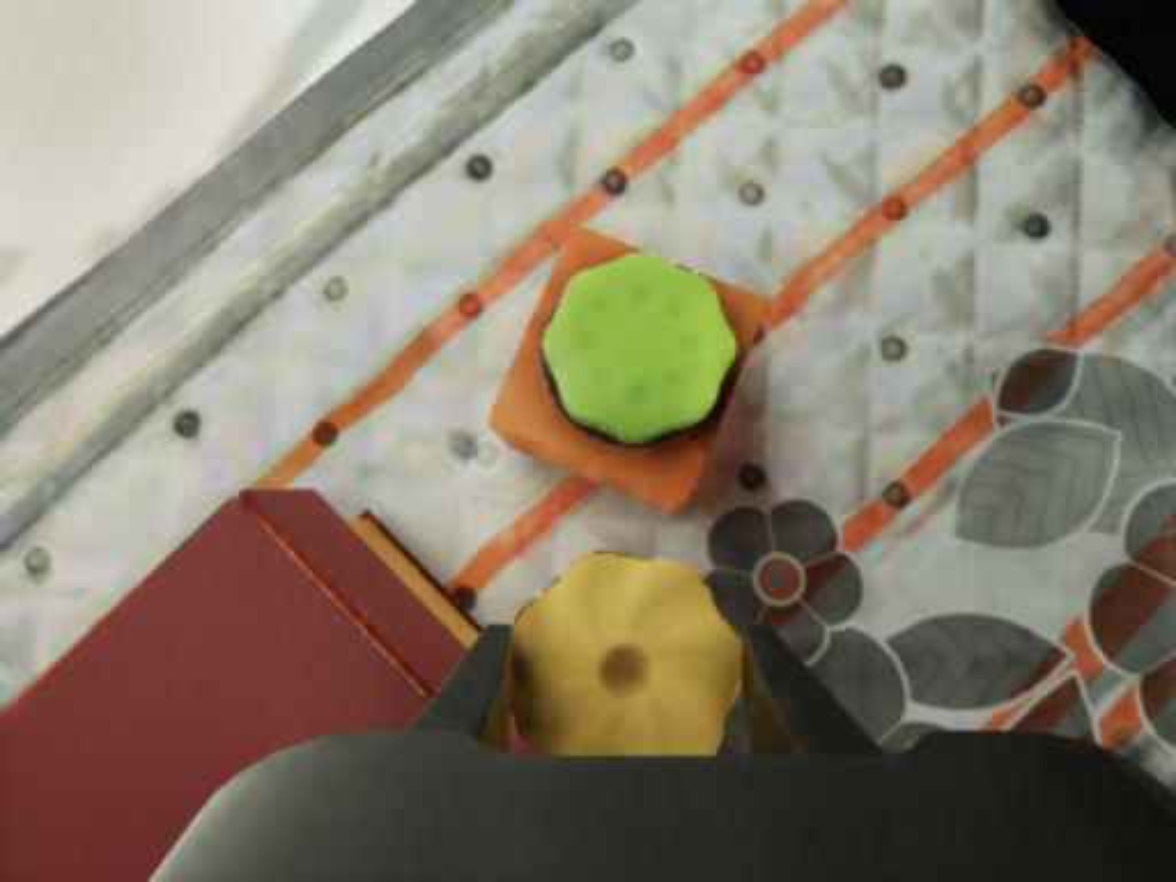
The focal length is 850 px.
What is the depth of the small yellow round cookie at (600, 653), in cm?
14.5
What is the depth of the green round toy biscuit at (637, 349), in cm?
20.8
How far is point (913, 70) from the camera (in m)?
0.290
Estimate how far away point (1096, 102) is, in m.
0.288
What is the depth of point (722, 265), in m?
0.283
